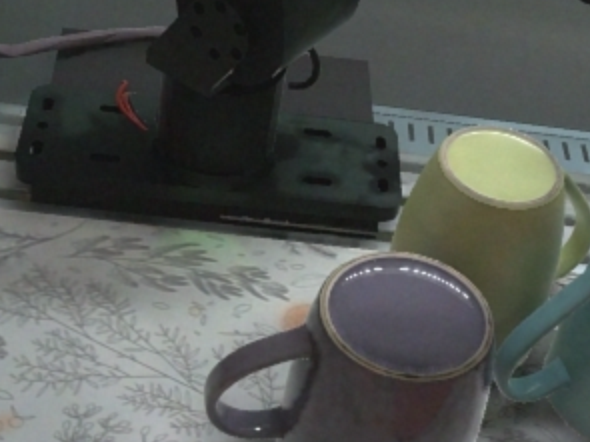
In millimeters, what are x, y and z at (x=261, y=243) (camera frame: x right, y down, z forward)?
(-17, 11, 708)

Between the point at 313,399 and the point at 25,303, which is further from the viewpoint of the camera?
the point at 25,303

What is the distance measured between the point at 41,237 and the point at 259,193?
0.111m

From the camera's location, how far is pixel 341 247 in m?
0.714

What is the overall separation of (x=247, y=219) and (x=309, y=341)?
0.170m

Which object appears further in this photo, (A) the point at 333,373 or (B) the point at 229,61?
(B) the point at 229,61

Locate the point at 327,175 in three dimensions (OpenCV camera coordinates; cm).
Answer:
(1.7, -2.4, 72.1)

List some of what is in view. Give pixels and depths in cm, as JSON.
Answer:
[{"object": "purple gray mug", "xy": [407, 371], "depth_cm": 54.1}]

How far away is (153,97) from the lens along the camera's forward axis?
74.9 cm

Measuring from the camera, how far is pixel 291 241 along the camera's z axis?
71.5 cm

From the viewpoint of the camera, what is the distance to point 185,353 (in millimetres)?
646

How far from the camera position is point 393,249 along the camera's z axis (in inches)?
25.59

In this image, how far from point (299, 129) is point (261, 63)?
11.9 cm

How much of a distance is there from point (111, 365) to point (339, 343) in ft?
0.450

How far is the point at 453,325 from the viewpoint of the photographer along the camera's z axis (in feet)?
1.853

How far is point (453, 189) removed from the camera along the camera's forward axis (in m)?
0.603

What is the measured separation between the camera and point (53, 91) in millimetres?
741

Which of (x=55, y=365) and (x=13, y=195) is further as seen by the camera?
(x=13, y=195)
